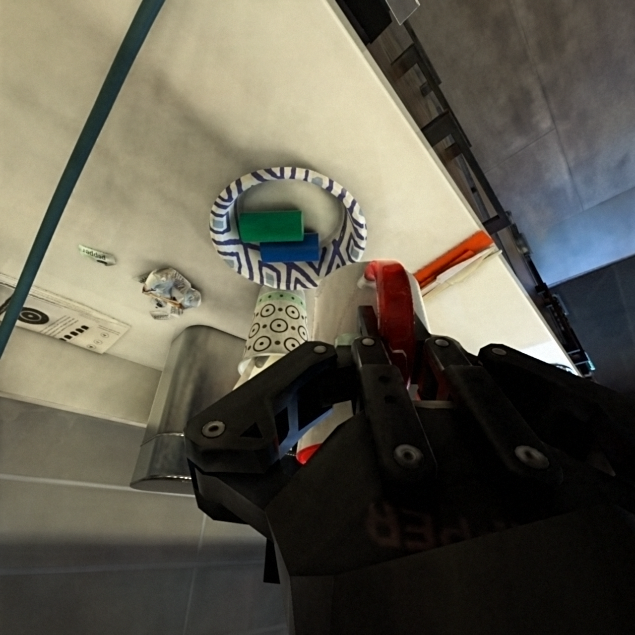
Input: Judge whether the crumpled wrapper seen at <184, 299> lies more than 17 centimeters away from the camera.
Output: Yes.
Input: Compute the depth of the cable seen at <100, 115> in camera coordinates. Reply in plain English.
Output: Seen from the camera, the cable seen at <100, 115> lies at a depth of 20.4 centimeters.
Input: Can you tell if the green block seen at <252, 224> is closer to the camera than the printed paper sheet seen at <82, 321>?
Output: Yes.
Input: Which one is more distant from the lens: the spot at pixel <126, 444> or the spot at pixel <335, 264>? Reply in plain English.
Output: Of the spot at pixel <126, 444> and the spot at pixel <335, 264>, the one sitting further away is the spot at pixel <126, 444>.
